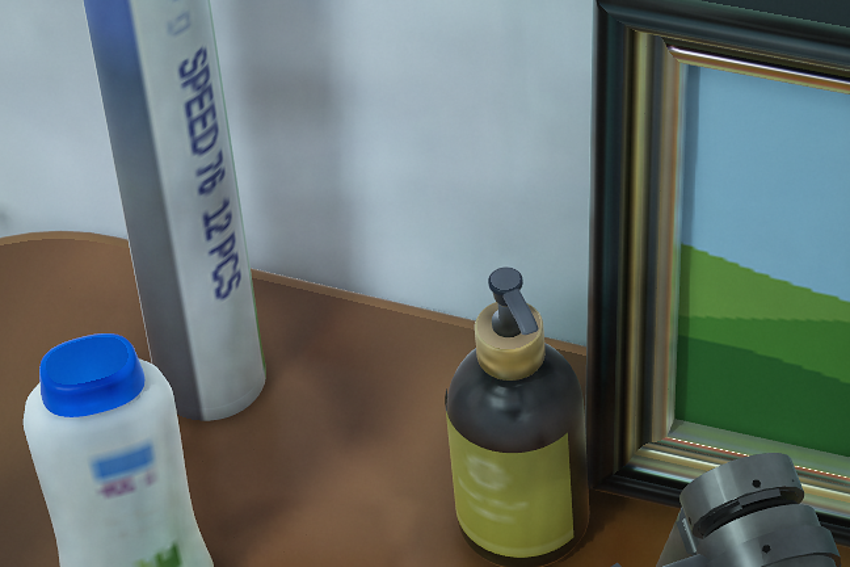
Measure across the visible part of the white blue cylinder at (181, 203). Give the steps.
Actual size ≈ 6.5 cm
Endpoints: (123, 215), (238, 193)
Apparent size = √((238 - 123)² + (215 - 193)²) = 117 px
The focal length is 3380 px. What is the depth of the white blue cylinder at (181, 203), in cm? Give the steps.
Distance = focal length · actual size / apparent size = 3380 · 6.5 / 117 = 187.8 cm
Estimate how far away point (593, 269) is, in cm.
180.7
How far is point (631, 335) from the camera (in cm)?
183.8
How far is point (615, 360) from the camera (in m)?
1.847
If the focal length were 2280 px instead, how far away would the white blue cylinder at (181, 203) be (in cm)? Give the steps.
Distance = focal length · actual size / apparent size = 2280 · 6.5 / 117 = 126.7 cm
